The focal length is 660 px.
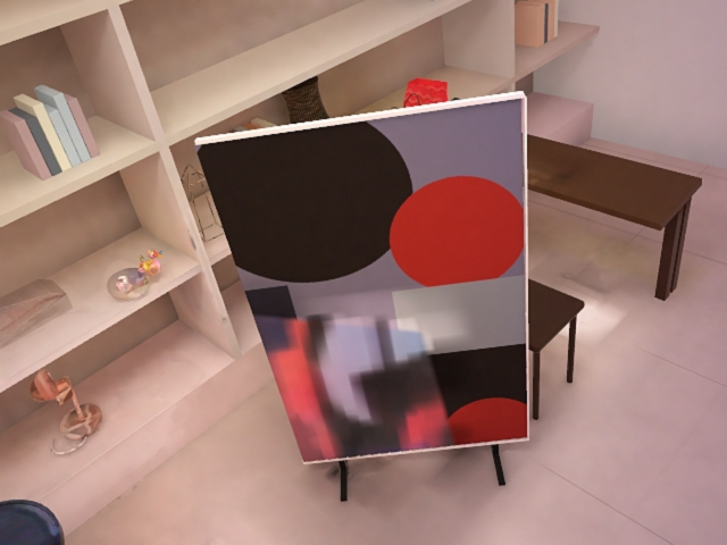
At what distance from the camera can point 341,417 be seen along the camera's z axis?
8.235 feet

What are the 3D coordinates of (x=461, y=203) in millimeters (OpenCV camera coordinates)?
(290, -203, 1959)

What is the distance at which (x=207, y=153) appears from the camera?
1844mm

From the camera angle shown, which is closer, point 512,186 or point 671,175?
point 512,186

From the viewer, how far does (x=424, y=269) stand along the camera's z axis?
6.894 ft

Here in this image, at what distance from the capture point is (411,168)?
188.6 cm

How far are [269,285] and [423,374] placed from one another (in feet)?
2.16

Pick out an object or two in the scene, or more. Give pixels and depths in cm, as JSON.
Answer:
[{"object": "tall painting", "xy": [358, 355], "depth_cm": 232.0}, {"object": "copper decoration", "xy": [77, 419], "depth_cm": 277.3}, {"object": "dark brown stool", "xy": [545, 303], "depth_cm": 267.1}]

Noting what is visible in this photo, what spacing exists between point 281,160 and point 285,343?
2.283ft

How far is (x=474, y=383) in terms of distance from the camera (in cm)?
241.5

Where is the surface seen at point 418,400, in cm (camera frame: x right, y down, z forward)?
(20.4, 47.4, 246.3)

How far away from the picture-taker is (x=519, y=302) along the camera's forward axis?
219.1 centimetres

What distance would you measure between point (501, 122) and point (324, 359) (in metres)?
1.02

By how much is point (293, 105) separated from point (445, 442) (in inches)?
66.11

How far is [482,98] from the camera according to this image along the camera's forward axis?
1.77 m

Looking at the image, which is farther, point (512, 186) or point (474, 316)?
point (474, 316)

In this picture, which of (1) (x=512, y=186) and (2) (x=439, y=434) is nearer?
(1) (x=512, y=186)

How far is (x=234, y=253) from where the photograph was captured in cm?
204.8
